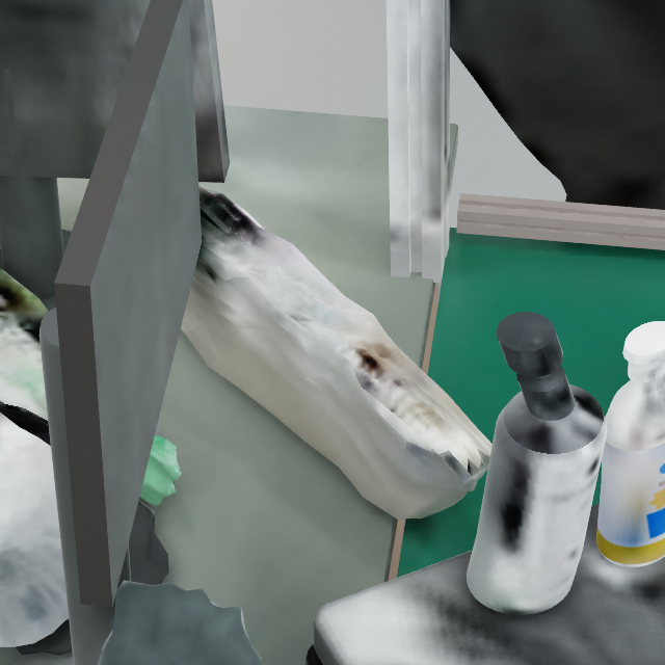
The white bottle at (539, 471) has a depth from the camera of 1.6 meters.
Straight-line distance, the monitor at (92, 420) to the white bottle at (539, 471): 0.3 meters.
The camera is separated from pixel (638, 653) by 1.7 meters.
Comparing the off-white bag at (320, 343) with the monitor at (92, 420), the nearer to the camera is the monitor.
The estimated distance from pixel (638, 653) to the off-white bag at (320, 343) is 0.4 meters.
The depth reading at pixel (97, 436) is 1.5 meters.
